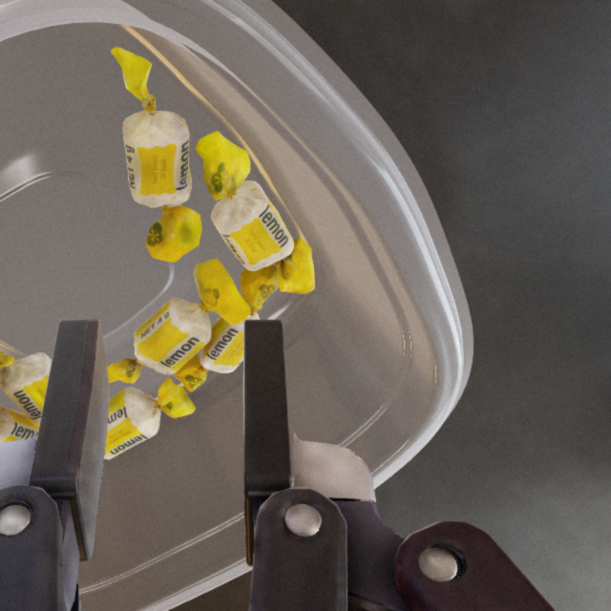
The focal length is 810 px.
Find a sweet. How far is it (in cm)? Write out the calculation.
Position in the image: (176, 234)
Opposite edges: (126, 157), (188, 148)
Size in the image = sqrt((188 - 126)^2 + (157 - 148)^2) = 63 px
Physical size ≈ 1.5 cm
Distance = focal length * physical size / size in the image = 810 * 1.5 / 63 = 19.3 cm
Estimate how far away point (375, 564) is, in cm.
11.0
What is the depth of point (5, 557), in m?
0.104
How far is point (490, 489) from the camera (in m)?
0.342
